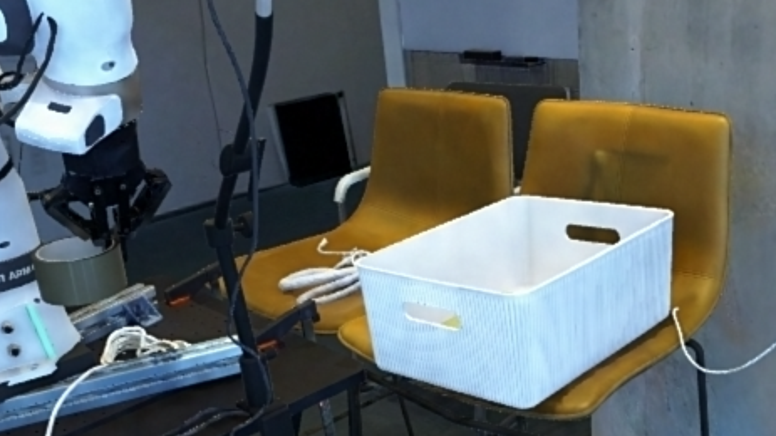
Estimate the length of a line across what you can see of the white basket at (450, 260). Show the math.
Actual size ≈ 44.5 cm
Edge pixels: (363, 296), (670, 307)
Apparent size = √((670 - 363)² + (307 - 296)²) = 307 px
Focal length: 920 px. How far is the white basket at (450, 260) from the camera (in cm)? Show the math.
Distance = focal length · actual size / apparent size = 920 · 44.5 / 307 = 133.4 cm
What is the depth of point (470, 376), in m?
1.166
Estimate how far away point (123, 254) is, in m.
0.991
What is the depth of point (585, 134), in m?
1.516
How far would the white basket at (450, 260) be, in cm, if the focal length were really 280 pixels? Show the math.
Distance = focal length · actual size / apparent size = 280 · 44.5 / 307 = 40.6 cm
